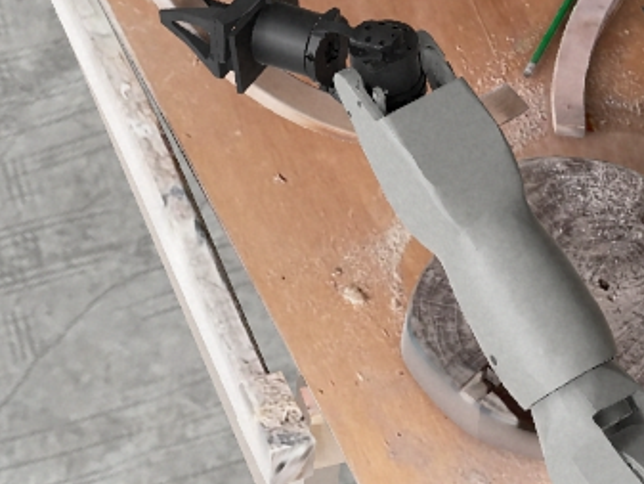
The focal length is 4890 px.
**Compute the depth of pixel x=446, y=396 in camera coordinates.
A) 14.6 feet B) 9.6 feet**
A) 14.6 feet

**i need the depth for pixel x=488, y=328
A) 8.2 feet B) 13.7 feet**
B) 13.7 feet

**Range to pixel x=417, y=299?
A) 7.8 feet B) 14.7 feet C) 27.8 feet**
B) 14.7 feet

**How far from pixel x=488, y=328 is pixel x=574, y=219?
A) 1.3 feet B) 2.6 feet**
A) 1.3 feet

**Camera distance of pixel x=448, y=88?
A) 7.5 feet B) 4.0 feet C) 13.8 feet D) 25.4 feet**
C) 13.8 feet

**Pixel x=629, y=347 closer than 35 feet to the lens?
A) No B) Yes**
B) Yes

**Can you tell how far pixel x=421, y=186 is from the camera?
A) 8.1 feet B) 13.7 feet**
B) 13.7 feet

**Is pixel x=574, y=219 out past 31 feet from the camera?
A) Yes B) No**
B) No

